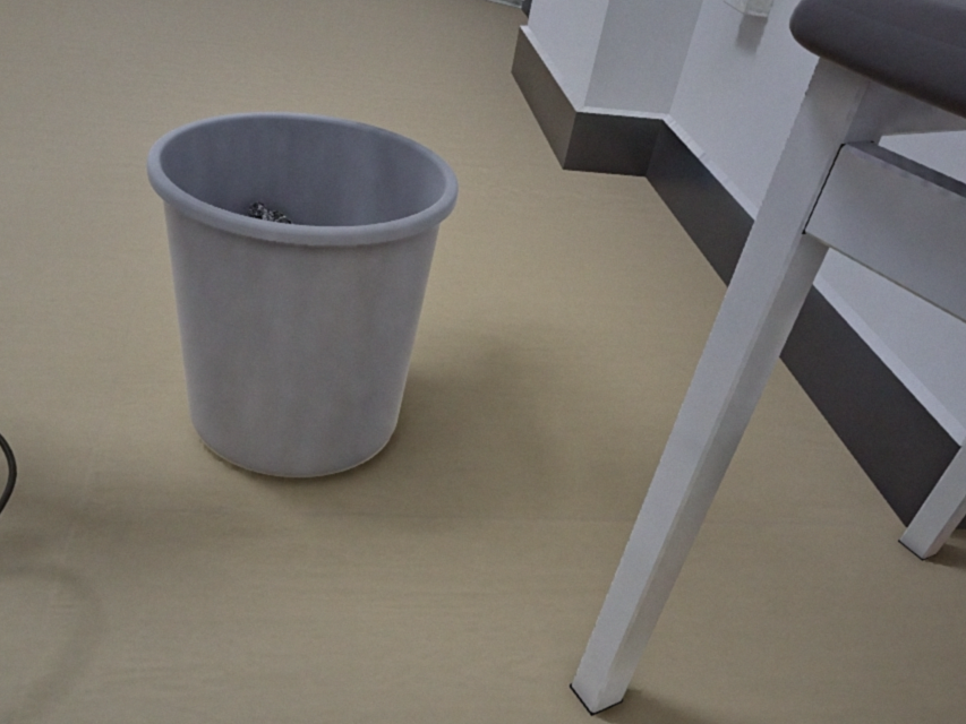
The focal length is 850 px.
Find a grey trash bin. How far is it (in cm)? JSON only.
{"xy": [297, 316], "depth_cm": 59.4}
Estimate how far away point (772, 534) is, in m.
0.73
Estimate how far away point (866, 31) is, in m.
0.29
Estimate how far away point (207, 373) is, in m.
0.66
